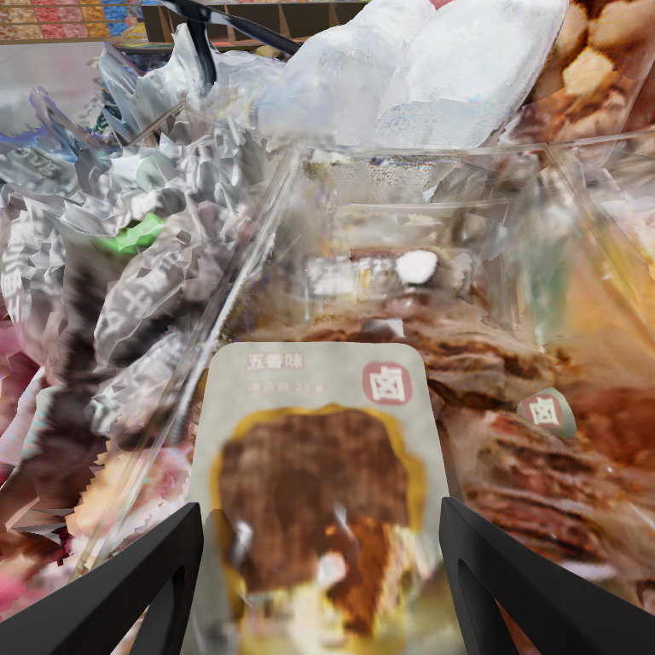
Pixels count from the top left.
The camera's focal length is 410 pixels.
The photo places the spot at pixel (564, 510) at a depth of 14.3 cm.
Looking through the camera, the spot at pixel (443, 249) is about 19.2 cm away.
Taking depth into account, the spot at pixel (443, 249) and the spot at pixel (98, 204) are 18.3 cm apart.
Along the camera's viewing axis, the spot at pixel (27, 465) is 14.6 cm out.
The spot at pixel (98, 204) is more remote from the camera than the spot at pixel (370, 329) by 4.4 cm.
